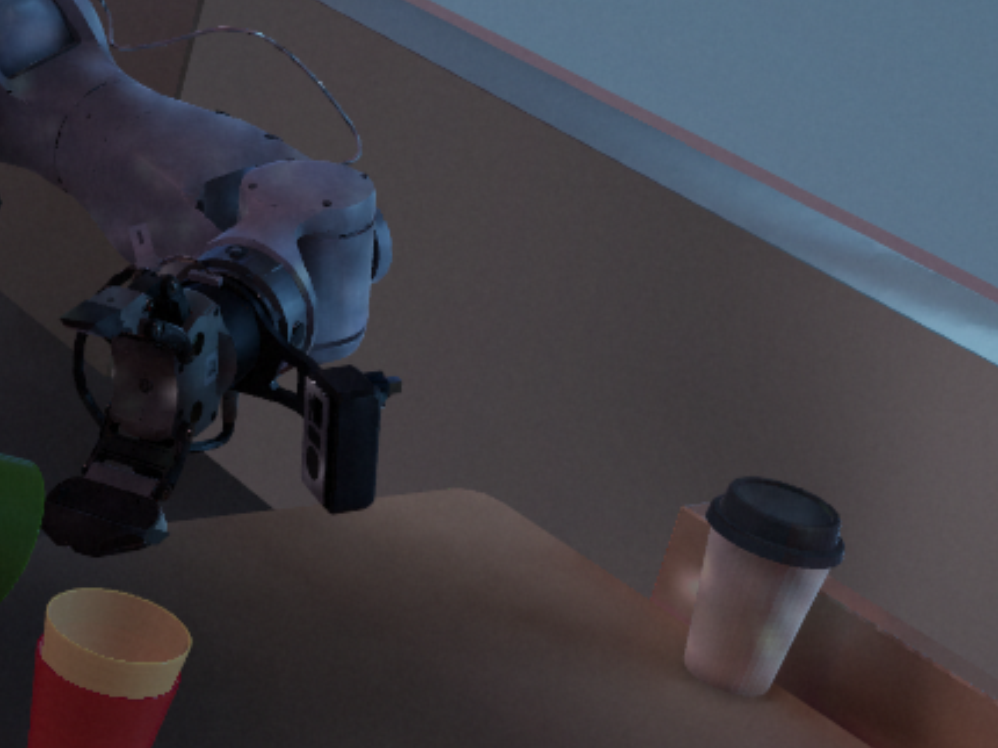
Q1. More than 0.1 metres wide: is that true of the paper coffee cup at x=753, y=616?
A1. No

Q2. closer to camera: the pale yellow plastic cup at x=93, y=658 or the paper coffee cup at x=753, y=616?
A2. The pale yellow plastic cup

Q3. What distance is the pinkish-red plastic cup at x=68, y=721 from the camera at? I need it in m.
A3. 1.27 metres

